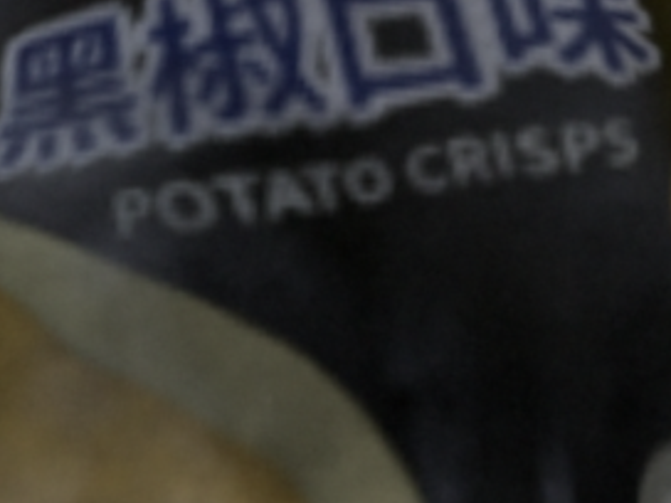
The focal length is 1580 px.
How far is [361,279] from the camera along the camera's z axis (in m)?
0.094

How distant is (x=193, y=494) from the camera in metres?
0.097

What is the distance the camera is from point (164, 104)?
0.306ft

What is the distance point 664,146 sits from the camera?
3.85 inches

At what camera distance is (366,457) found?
9.6cm

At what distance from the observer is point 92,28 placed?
0.312 ft

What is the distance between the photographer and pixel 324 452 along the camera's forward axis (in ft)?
0.315

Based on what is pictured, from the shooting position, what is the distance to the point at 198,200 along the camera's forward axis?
94 millimetres
